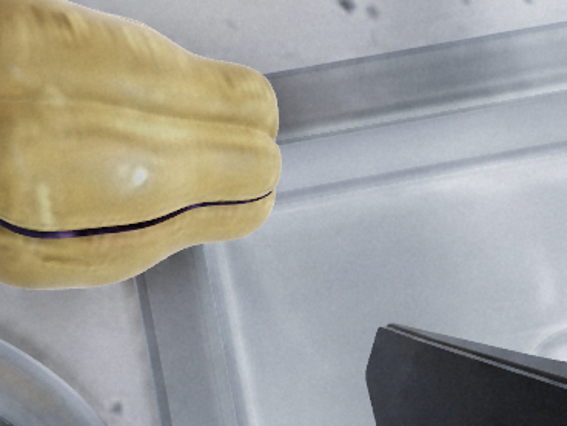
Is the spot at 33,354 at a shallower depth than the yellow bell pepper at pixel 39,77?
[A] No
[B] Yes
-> A
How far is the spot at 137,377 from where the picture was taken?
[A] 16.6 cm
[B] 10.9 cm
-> A
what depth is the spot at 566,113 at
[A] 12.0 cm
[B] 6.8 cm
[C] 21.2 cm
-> C
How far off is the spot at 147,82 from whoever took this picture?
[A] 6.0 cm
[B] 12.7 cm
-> B
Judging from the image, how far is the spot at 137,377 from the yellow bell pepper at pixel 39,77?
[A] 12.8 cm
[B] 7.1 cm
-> B
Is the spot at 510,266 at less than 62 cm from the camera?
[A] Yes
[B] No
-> A
